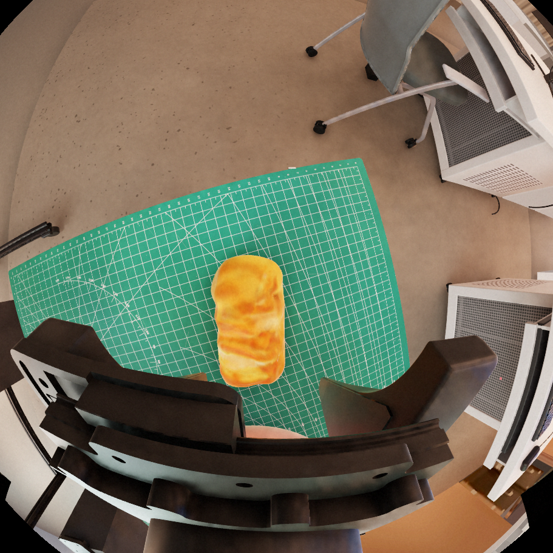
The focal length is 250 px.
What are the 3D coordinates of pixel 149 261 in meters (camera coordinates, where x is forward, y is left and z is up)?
(0.214, 0.120, 0.013)

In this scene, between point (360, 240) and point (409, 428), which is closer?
point (409, 428)

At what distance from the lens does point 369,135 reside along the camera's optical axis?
1.021 metres

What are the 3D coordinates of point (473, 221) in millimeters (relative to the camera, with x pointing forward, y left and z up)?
(1170, -1205, 323)

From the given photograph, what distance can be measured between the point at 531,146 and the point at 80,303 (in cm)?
132.3

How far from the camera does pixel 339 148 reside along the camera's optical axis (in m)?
0.997

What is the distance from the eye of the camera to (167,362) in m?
0.222

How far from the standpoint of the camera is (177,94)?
85.6cm

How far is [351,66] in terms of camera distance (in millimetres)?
989

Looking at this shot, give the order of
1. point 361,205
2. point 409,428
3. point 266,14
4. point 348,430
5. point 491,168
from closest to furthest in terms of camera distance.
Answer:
point 409,428 → point 348,430 → point 361,205 → point 491,168 → point 266,14

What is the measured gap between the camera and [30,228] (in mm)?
762

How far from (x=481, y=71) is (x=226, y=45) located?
115.9 cm

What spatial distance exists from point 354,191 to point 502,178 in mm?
1333

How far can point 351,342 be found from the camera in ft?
0.833

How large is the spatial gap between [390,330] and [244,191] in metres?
0.219

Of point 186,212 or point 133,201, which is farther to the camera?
point 133,201

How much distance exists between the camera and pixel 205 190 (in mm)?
220
